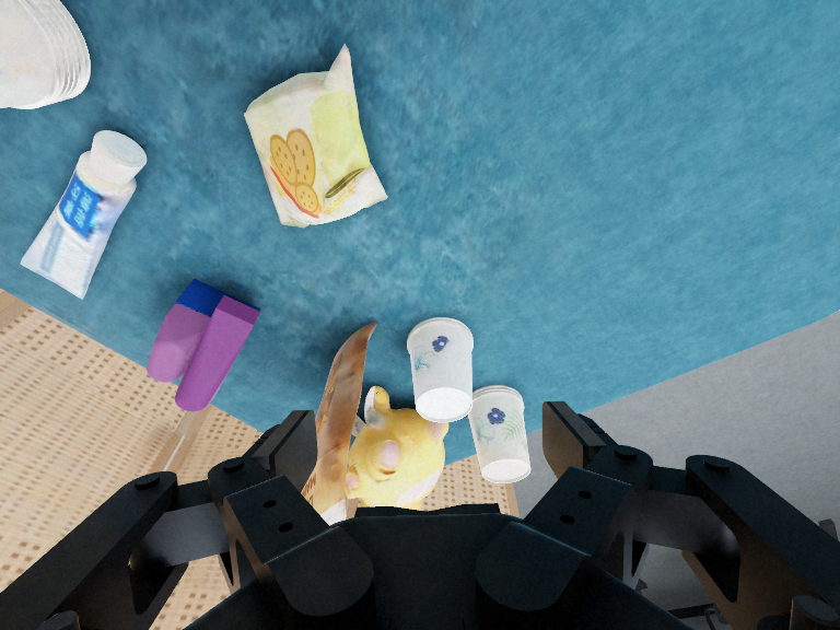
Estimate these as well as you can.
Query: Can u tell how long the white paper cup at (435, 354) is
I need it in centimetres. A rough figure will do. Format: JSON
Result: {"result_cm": 11}
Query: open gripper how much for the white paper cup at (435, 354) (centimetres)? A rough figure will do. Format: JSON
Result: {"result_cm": 6}
